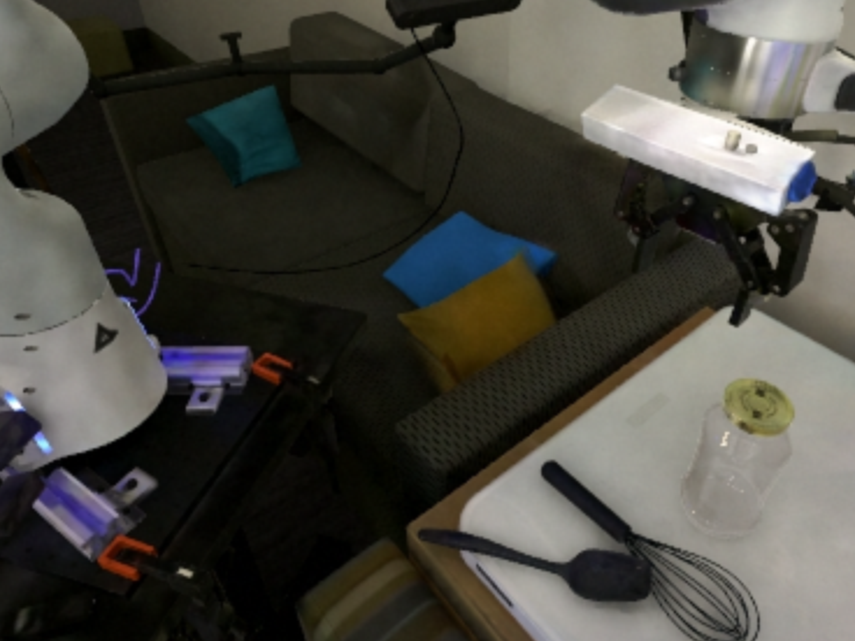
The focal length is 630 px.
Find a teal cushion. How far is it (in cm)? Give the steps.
Position in the image: (238, 147)
Edge pixels: (230, 102), (256, 178)
Size in pixels = √((256 - 230)² + (178 - 102)²) = 80 px
Real size ≈ 23.3 cm
Depth = focal length · real size / size in pixels = 630 · 23.3 / 80 = 183.5 cm
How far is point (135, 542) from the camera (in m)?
0.583
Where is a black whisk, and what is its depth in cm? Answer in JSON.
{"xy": [595, 512], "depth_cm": 68.4}
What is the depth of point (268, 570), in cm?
134.0
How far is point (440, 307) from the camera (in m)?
1.141
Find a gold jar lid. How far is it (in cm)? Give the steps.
Position in the image: (753, 395)
Edge pixels: (723, 407), (794, 407)
Size in pixels = 794 - 723 = 71 px
Real size ≈ 6.9 cm
Depth = focal length · real size / size in pixels = 630 · 6.9 / 71 = 61.2 cm
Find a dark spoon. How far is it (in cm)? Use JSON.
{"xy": [595, 570], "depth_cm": 65.3}
